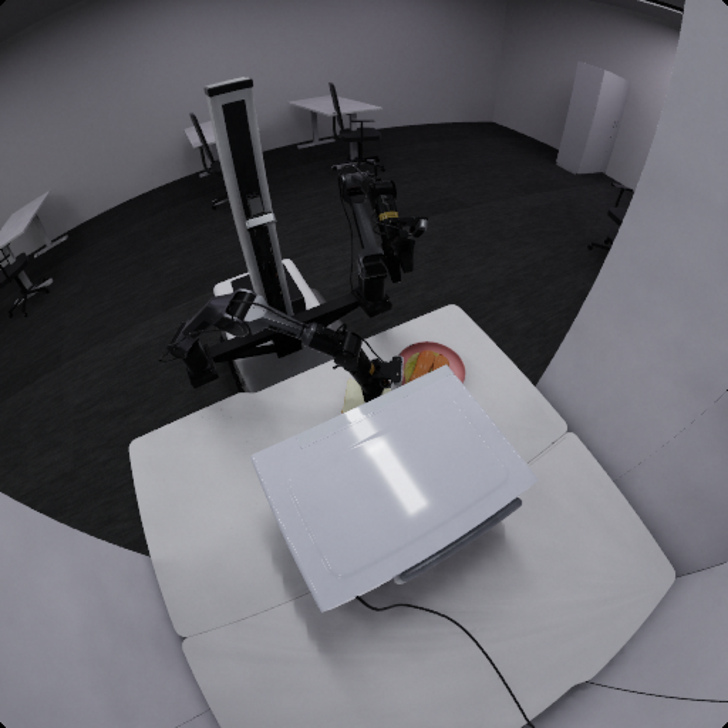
When the white microwave oven @ 344,538 and the point at 457,605 are compared by distance to the camera, the closer is the white microwave oven @ 344,538.
The depth at the point at 727,512 is 0.442 m.
As for the point at 644,553 and the point at 249,720, the farther away is the point at 644,553.
The straight-line distance between the white microwave oven @ 344,538 and the point at 249,720 is 0.558 m.
